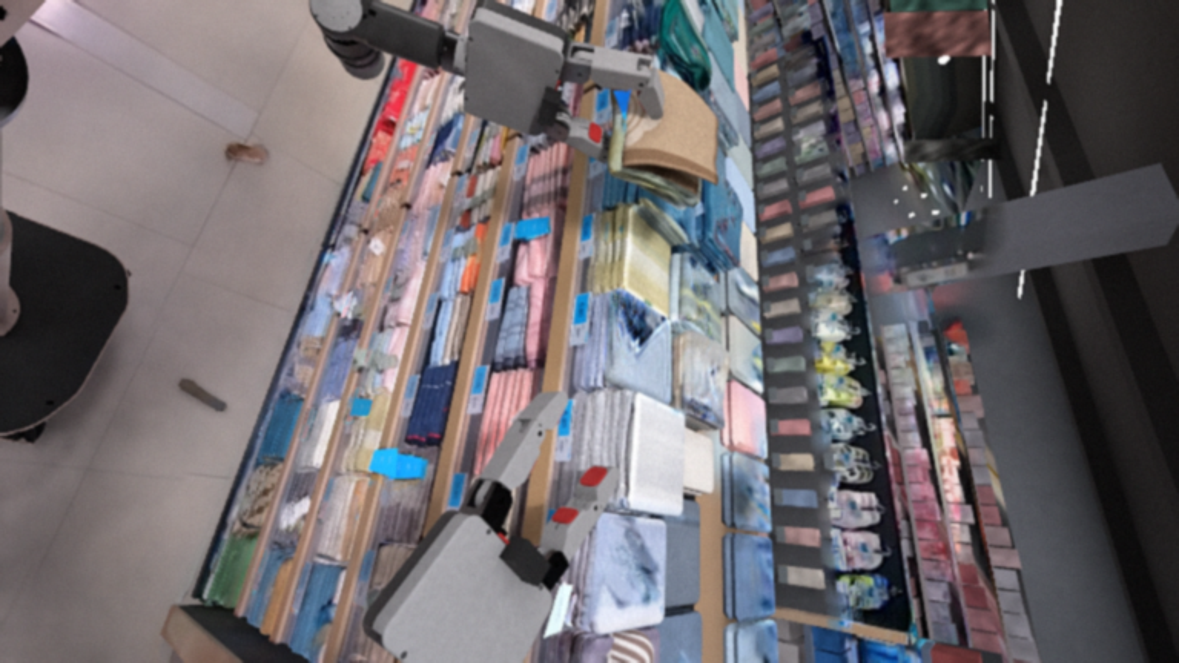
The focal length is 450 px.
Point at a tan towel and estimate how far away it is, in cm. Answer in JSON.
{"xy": [670, 137], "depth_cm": 60.7}
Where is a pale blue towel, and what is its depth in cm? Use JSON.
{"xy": [625, 588], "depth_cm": 63.9}
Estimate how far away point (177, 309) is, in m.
1.452
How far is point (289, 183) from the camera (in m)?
1.778
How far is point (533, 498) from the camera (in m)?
0.677
